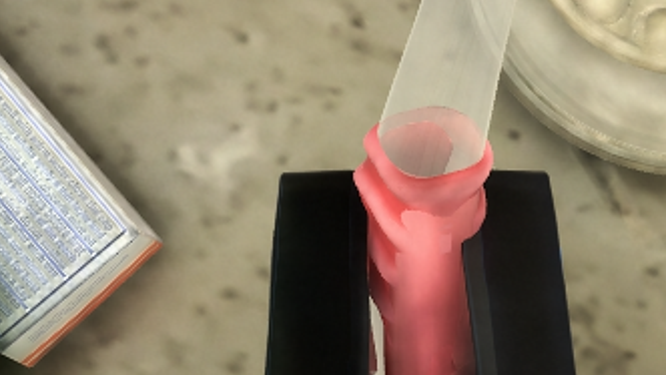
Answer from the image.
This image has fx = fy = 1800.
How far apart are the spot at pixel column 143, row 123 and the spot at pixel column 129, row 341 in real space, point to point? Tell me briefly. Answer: 4.4 centimeters or so.
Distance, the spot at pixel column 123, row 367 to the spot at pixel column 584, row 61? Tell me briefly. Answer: My estimate is 10.9 centimeters.
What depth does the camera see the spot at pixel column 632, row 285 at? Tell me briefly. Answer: It's roughly 35.6 centimeters from the lens.
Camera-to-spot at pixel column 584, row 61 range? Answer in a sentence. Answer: The spot at pixel column 584, row 61 sits about 35.8 centimeters away.
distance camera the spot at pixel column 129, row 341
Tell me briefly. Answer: Around 35.3 centimeters.
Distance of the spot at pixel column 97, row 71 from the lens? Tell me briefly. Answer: It's about 36.6 centimeters away.
